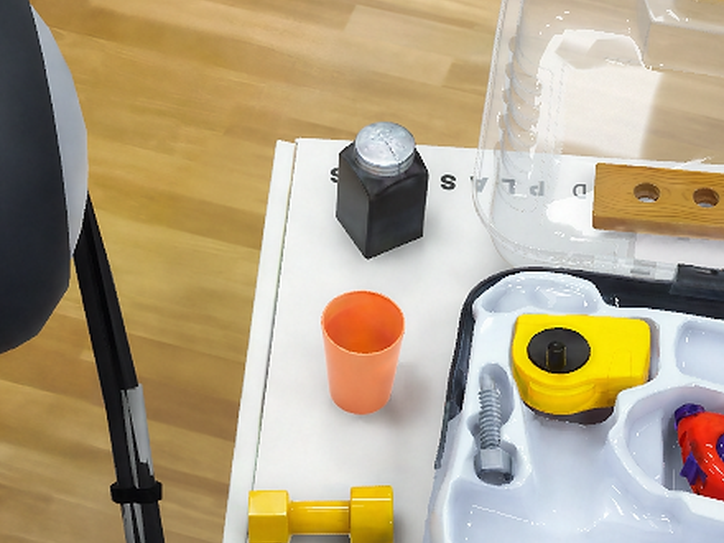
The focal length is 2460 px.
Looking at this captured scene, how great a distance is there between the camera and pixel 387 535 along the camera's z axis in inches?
44.40

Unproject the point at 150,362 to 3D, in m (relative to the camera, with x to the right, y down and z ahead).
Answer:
(-0.117, 0.050, 1.361)

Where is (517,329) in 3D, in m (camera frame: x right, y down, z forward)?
(0.074, 0.028, 1.166)

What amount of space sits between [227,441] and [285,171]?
0.149 meters

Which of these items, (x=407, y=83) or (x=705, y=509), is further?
(x=407, y=83)

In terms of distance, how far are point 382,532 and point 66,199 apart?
0.595 metres

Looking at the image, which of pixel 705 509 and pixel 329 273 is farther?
pixel 329 273

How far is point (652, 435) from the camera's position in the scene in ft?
3.742

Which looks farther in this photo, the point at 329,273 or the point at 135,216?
the point at 135,216

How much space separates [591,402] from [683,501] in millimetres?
71

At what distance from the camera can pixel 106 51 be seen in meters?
1.522

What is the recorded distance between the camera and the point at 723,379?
3.815 feet

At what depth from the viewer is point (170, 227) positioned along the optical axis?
1427 mm

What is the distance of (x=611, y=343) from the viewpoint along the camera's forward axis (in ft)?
3.802

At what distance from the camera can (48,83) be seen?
0.549 m

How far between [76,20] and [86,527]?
386mm

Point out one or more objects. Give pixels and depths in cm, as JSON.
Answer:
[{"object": "orange cup", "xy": [362, 364], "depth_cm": 116.0}, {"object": "black salt shaker", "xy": [372, 193], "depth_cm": 122.3}, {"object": "yellow toy", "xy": [589, 372], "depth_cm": 114.4}, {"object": "grey toy screw", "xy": [486, 458], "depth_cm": 111.4}]

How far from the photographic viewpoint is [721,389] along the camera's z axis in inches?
45.17
